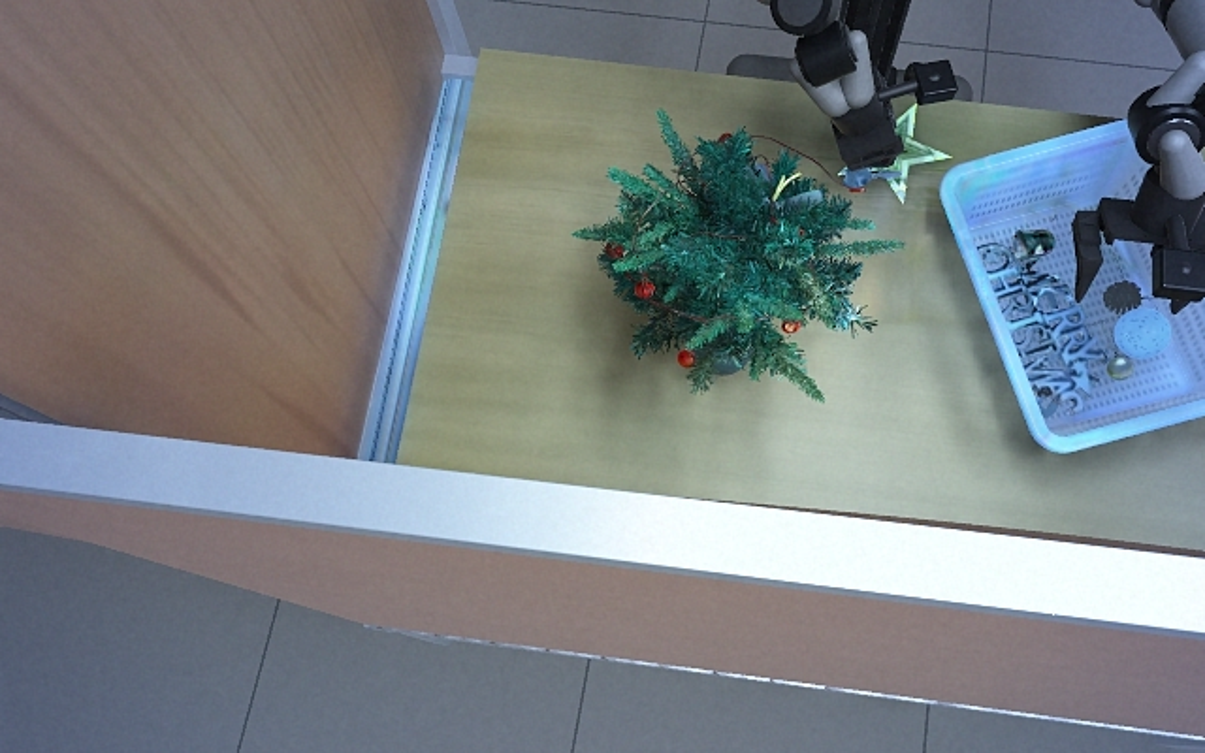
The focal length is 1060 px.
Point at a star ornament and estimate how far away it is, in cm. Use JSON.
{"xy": [899, 183], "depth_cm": 133.5}
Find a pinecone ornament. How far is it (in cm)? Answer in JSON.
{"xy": [1113, 300], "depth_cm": 124.3}
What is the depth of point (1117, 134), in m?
1.222
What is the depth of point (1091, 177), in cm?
128.1
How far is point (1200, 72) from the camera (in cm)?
89.4
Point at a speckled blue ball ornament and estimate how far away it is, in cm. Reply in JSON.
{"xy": [1141, 339], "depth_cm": 119.9}
